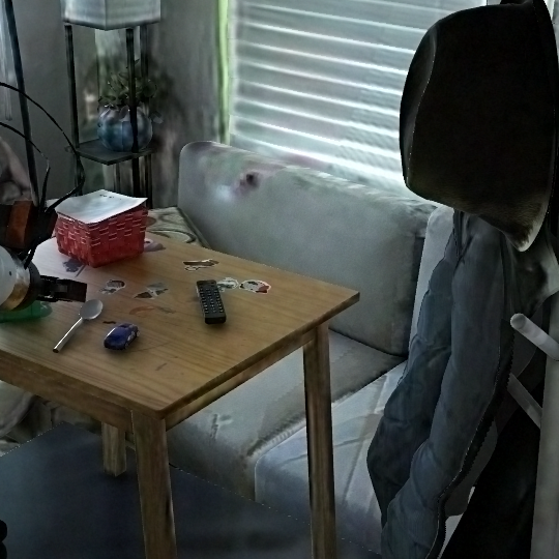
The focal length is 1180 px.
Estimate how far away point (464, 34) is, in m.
1.168
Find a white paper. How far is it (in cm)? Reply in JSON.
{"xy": [75, 209], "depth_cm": 211.0}
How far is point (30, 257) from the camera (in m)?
1.524
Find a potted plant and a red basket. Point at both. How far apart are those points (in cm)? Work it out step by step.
Potted plant: at (117, 129), depth ~ 365.8 cm
Red basket: at (93, 241), depth ~ 204.0 cm
Gap across the image ~ 40.8 cm
Depth gap = 365.8 - 204.0 = 161.8 cm
Total distance = sqrt(gap across the image**2 + depth gap**2) = sqrt(40.8**2 + 161.8**2) = 166.9 cm
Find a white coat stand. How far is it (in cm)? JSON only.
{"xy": [549, 533], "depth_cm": 137.4}
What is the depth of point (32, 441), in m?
2.548
